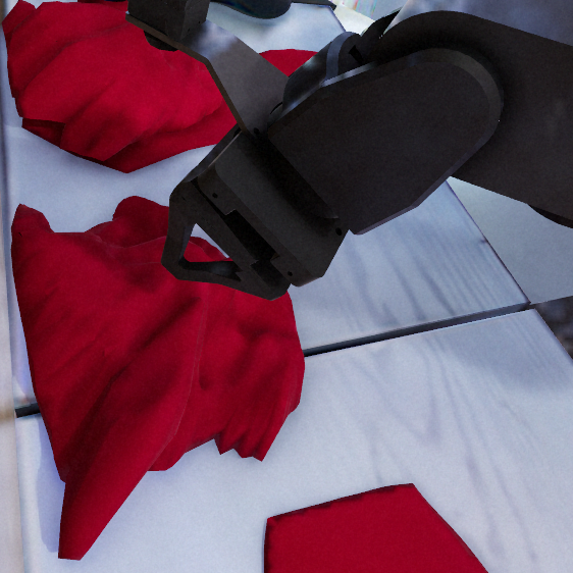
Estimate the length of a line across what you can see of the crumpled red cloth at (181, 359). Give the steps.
True size ≈ 16.7 cm
Opposite edges: (32, 384), (299, 341)
Apparent size = sqrt((299 - 32)^2 + (384 - 341)^2) = 270 px
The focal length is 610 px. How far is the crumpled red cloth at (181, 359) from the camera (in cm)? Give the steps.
Depth = focal length * true size / apparent size = 610 * 16.7 / 270 = 37.7 cm
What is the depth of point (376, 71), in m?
0.197
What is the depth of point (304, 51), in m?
0.728
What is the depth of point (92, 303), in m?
0.363
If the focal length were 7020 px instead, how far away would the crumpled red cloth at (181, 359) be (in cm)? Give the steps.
Depth = focal length * true size / apparent size = 7020 * 16.7 / 270 = 434.2 cm
